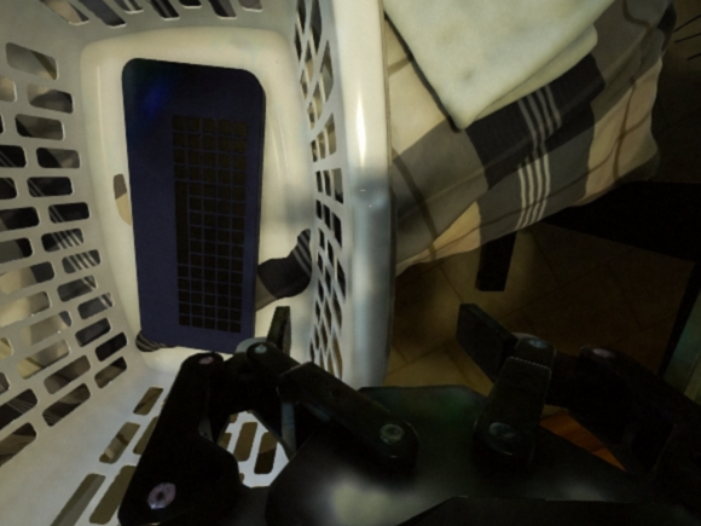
> What size is the keyboard along its longest edge (inches)? Round it. Digits only.
15
> How wide is the keyboard (inches)? Round it. Digits only.
7
> Give me the range from the camera to the keyboard. (Unit: inches) Round it. Digits only.
15
